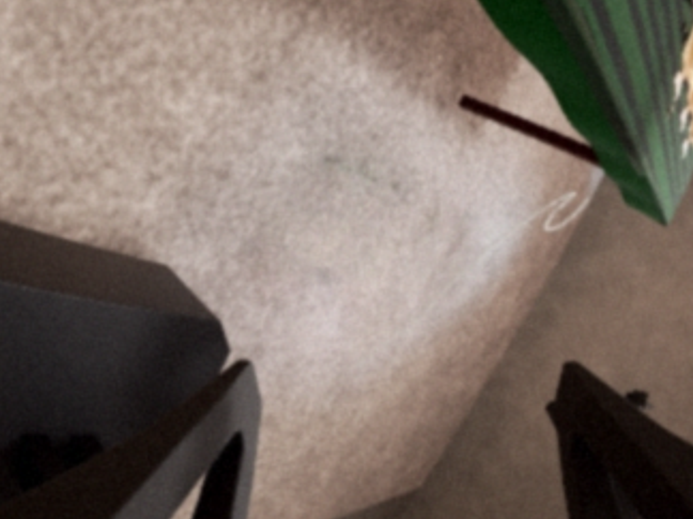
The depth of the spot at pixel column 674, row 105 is 78.6 centimeters.
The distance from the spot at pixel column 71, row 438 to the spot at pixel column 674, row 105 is 116.8 centimeters.
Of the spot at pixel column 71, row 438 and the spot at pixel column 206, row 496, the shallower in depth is the spot at pixel column 206, row 496.
